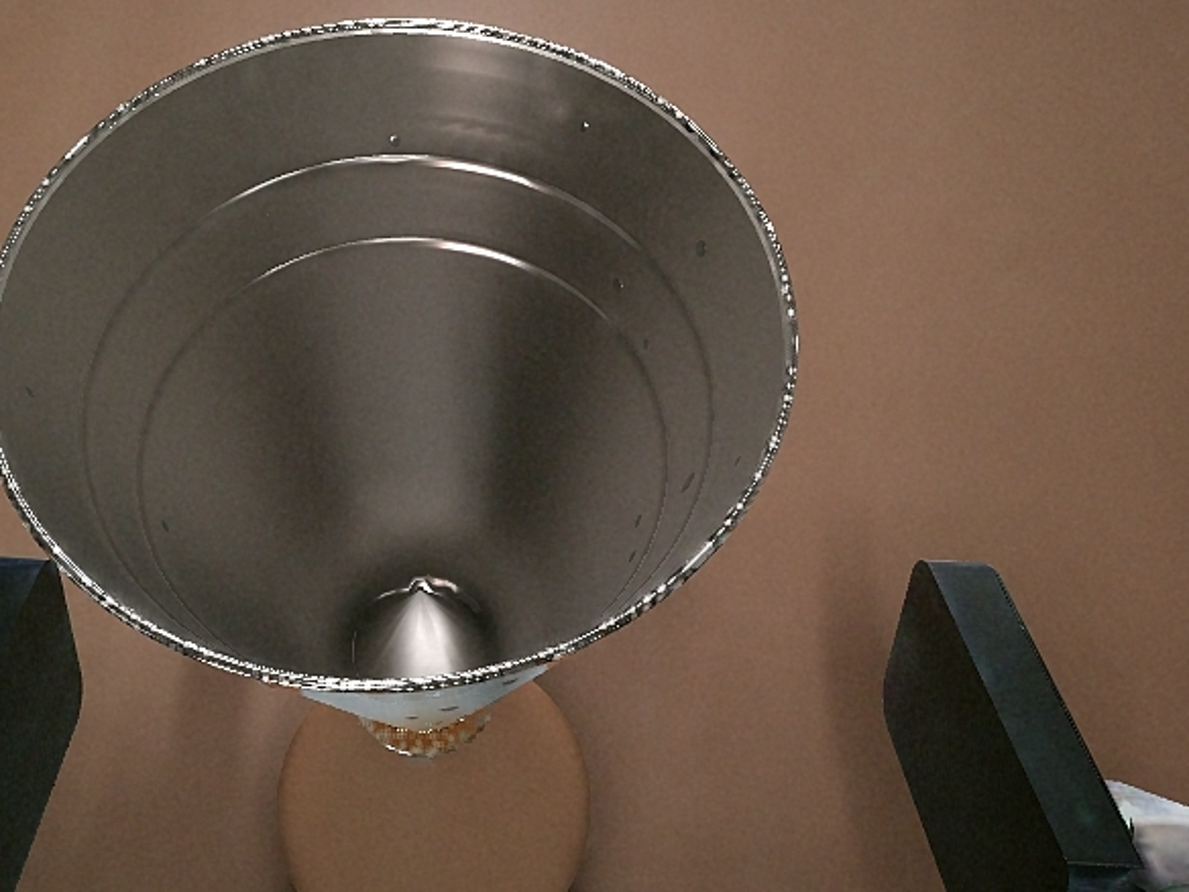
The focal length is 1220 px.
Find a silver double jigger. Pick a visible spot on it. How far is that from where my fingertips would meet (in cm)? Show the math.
Where the fingertips would meet: at (493, 551), depth: about 13.8 cm
Silver double jigger: at (379, 267), depth: about 9.7 cm
Ahead = object depth - fingertip depth = 9.7 - 13.8 = -4.1 cm
Right of the fingertips: about -1.0 cm
Down from the fingertips: about -2.7 cm
Total distance = sqrt(ahead^2 + right^2 + down^2) = sqrt((-4.1)^2 + (-1.0)^2 + (-2.7)^2) = 5.0 cm
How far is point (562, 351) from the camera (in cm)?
9.7
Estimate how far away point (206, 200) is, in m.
0.087
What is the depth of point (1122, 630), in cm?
18.5
